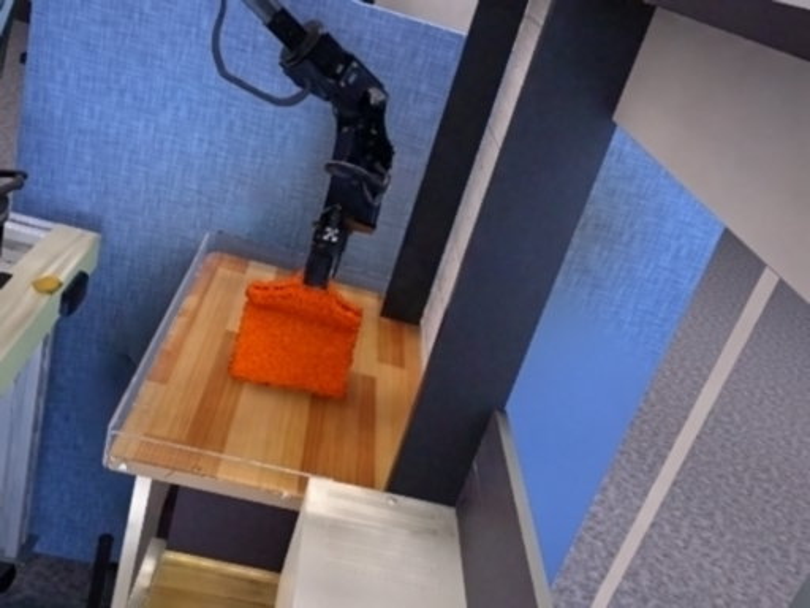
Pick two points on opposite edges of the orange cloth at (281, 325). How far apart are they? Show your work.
True size ~ 10.1 cm
Edges: (242, 317), (354, 342)
Apparent size = sqrt((354 - 242)**2 + (342 - 317)**2) = 115 px
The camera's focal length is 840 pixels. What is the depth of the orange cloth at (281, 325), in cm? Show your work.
Depth = focal length * true size / apparent size = 840 * 10.1 / 115 = 73.8 cm
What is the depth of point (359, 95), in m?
0.721
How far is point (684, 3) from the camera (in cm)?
28.8
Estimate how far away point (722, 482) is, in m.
1.916
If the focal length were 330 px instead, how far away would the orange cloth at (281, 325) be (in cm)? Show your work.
Depth = focal length * true size / apparent size = 330 * 10.1 / 115 = 29.0 cm
